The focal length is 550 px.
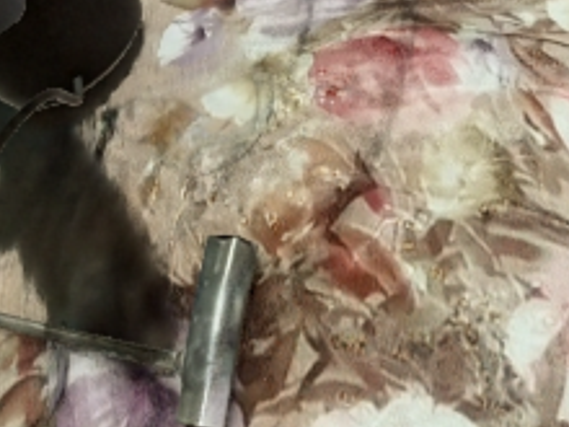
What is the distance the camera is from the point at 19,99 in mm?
297

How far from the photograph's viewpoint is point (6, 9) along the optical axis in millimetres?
195

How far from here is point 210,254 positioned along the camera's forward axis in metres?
0.23

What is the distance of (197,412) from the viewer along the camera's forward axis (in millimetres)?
202

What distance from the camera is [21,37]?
0.26m

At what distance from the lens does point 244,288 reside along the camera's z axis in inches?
8.84

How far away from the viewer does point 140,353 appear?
0.752 feet

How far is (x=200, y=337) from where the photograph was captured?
8.40 inches

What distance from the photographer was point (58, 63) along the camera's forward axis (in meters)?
0.28
